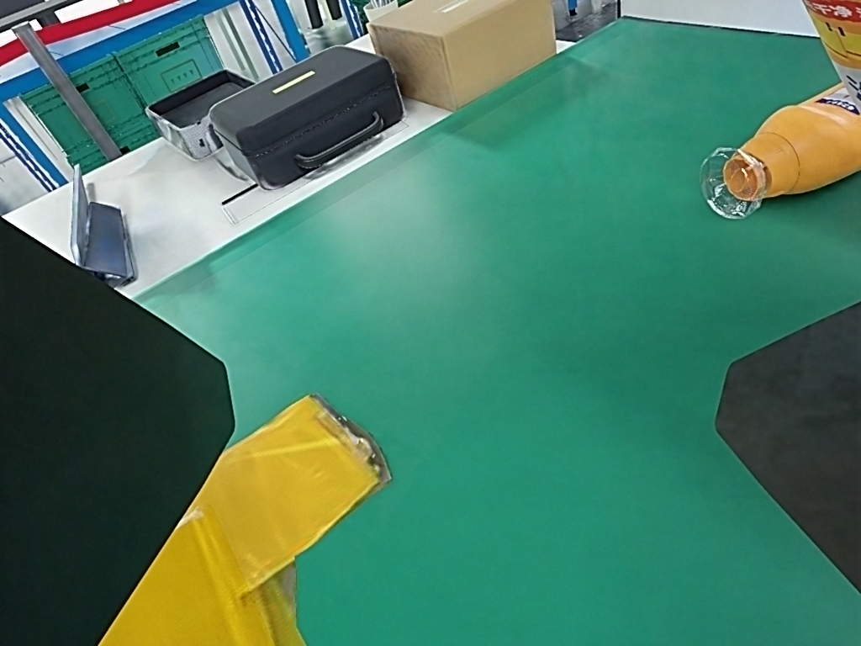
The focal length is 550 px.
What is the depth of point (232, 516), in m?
0.417
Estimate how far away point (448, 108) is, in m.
0.843
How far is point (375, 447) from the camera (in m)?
0.426
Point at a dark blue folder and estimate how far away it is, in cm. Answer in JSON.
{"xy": [108, 252], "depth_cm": 75.4}
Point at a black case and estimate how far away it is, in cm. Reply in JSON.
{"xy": [334, 101], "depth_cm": 78.9}
